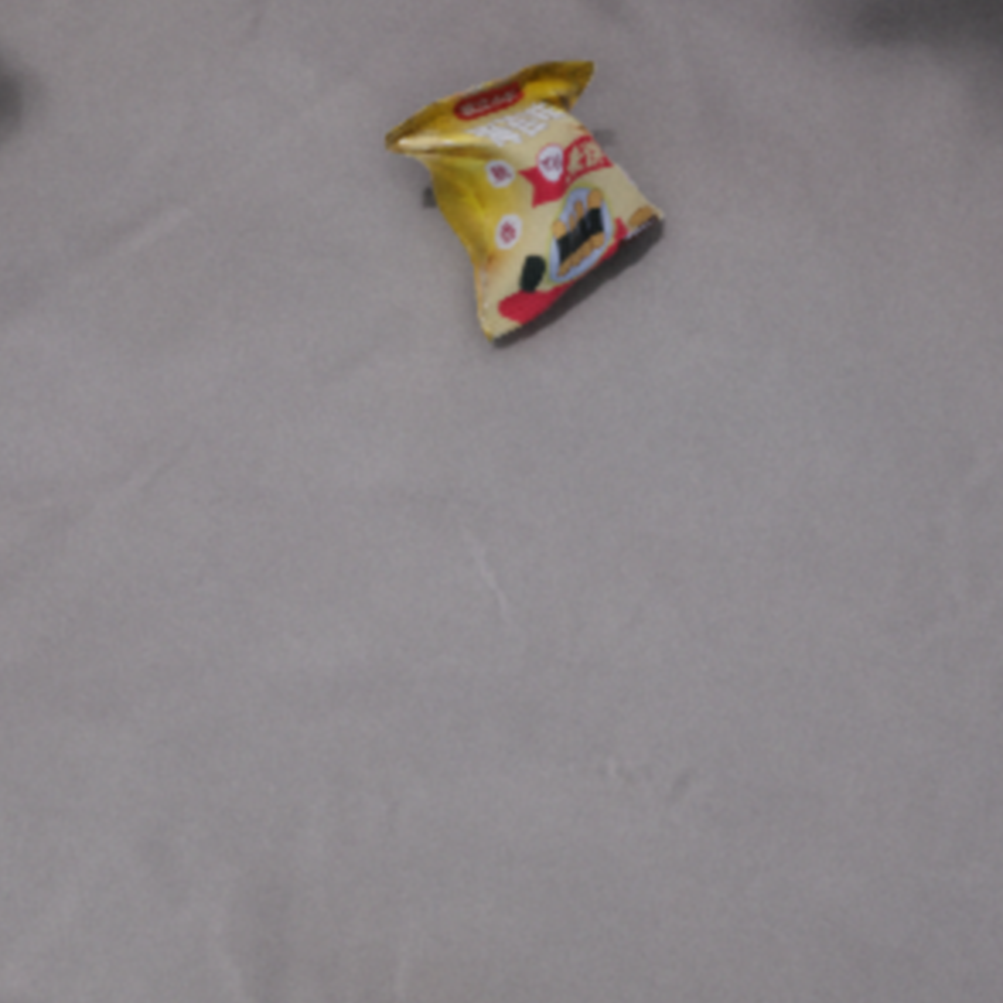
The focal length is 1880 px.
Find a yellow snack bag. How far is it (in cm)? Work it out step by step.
Pixel: (506, 155)
Endpoints: (480, 85), (580, 275)
Span in pixels = √((580 - 480)² + (275 - 85)²) = 215 px
Actual span ≈ 7.4 cm
Depth = focal length × actual span / span in pixels = 1880 × 7.4 / 215 = 64.7 cm
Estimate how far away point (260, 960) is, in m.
0.527
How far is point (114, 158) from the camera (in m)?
0.645
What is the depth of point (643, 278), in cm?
67.2
